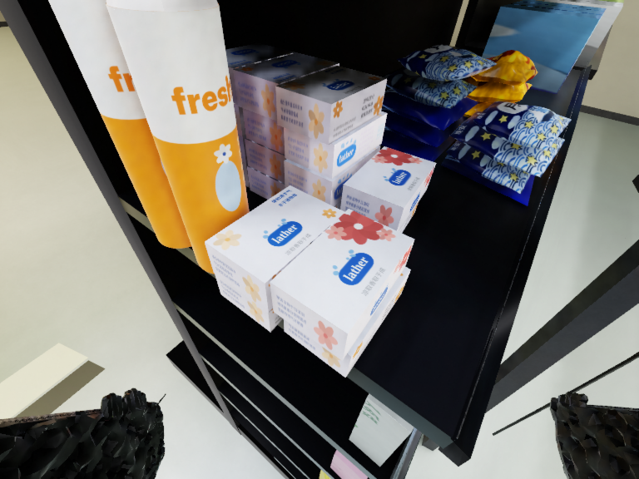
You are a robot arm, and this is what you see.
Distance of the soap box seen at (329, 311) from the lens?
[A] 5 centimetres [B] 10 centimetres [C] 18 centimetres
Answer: C
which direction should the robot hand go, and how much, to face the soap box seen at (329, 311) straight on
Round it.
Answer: left 0 centimetres, then up 1 centimetre
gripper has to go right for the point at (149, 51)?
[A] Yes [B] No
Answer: B
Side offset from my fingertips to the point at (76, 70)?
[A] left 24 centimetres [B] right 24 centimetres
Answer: A
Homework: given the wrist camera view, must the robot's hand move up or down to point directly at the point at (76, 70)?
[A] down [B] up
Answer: B
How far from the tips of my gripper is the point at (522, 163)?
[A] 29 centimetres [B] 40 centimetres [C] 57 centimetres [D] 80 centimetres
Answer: B
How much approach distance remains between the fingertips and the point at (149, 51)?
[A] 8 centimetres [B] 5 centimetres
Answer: A
